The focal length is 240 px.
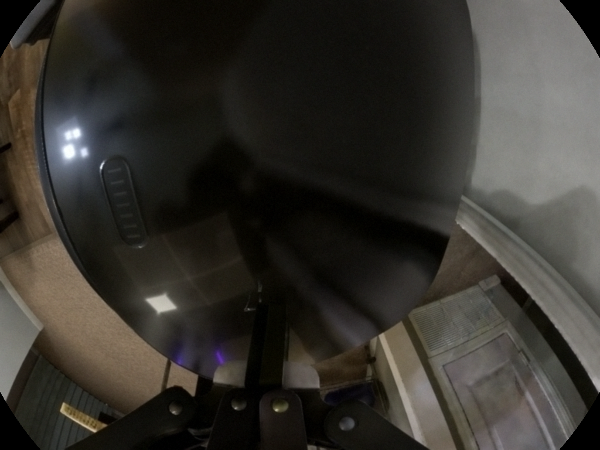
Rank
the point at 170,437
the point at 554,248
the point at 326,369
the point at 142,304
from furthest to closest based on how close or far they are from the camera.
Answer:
the point at 326,369 > the point at 554,248 > the point at 142,304 > the point at 170,437

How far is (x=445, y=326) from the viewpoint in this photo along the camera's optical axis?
1.047 m

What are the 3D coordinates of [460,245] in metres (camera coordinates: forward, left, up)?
(1.020, -0.823, -0.107)

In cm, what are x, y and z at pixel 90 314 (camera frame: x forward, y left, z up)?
(106.5, 140.6, -60.0)

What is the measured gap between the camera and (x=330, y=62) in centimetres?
7.9

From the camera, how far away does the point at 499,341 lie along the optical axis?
0.844m

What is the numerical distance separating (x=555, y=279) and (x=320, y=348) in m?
0.282

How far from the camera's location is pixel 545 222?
177 mm

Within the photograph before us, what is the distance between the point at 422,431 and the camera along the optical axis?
0.585 meters

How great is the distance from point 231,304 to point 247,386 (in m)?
0.060

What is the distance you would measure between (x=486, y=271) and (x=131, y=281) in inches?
66.53

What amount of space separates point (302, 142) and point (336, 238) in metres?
0.051

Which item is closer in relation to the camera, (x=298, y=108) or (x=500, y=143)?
(x=298, y=108)

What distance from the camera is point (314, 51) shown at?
0.075 meters

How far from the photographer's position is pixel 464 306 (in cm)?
111.4

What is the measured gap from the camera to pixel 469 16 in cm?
10.6

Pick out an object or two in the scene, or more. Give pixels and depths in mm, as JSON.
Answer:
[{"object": "closet door", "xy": [506, 387], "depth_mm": 624}]

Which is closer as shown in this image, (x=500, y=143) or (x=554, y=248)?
(x=554, y=248)
